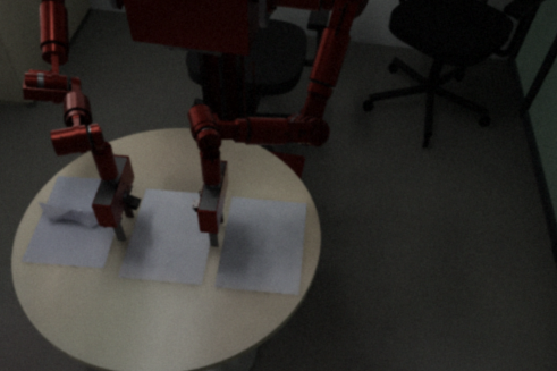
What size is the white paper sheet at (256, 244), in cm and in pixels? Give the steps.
True span: about 20.4 cm
Edge pixels: (223, 241), (302, 249)
Apparent span = sqrt((302 - 223)^2 + (249 - 241)^2) = 79 px
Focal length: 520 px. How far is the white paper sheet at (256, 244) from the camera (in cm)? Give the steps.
Distance from the camera = focal length * true span / apparent span = 520 * 20.4 / 79 = 134.3 cm
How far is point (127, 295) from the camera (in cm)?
124.0
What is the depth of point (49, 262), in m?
1.285
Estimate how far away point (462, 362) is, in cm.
190.4
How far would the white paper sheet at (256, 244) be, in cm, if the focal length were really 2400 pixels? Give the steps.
Distance from the camera = focal length * true span / apparent span = 2400 * 20.4 / 79 = 619.7 cm
